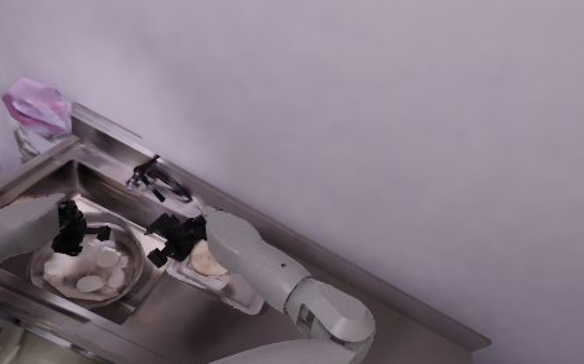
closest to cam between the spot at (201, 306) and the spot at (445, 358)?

Should be the spot at (201, 306).

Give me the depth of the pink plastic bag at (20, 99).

It's about 117 cm away.

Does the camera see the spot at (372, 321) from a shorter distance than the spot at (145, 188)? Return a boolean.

True

